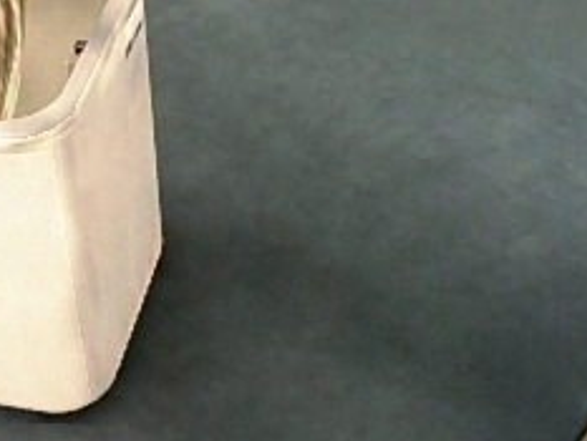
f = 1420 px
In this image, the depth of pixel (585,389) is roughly 0.643 m.
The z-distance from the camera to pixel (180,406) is 0.636 m.
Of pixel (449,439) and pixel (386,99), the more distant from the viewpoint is pixel (386,99).
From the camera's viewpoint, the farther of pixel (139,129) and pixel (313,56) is pixel (313,56).
